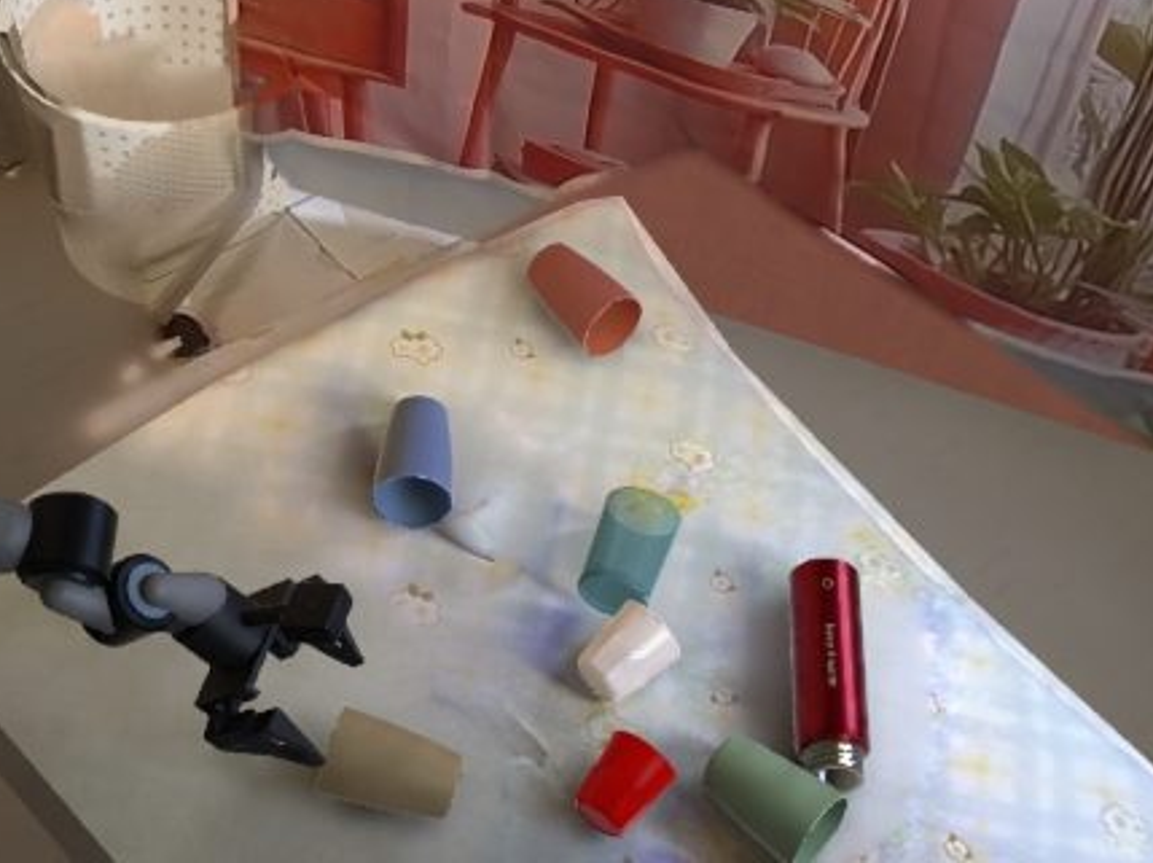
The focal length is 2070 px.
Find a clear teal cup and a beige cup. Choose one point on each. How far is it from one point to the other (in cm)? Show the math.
Clear teal cup: pixel (614, 565), depth ≈ 174.9 cm
Beige cup: pixel (380, 781), depth ≈ 160.8 cm
Offset in the image plane ≈ 23.6 cm
Depth offset = 174.9 − 160.8 = 14.1 cm
Total distance = √(offset in the image plane² + depth offset²) = √(23.6² + 14.1²) = 27.5 cm
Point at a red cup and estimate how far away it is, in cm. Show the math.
Location: (603, 799)
Edge pixels: (583, 816), (653, 747)
Apparent size = √((653 − 583)² + (816 − 747)²) = 98 px
True size ≈ 7.9 cm
Depth = focal length × true size / apparent size = 2070 × 7.9 / 98 = 166.9 cm
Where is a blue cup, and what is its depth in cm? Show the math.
Location: (428, 490)
Edge pixels: (412, 395), (412, 528)
Apparent size = 528 − 395 = 133 px
True size ≈ 12.0 cm
Depth = focal length × true size / apparent size = 2070 × 12.0 / 133 = 186.8 cm
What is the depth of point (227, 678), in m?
1.529
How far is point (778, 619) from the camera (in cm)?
181.2
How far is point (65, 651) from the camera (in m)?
1.704
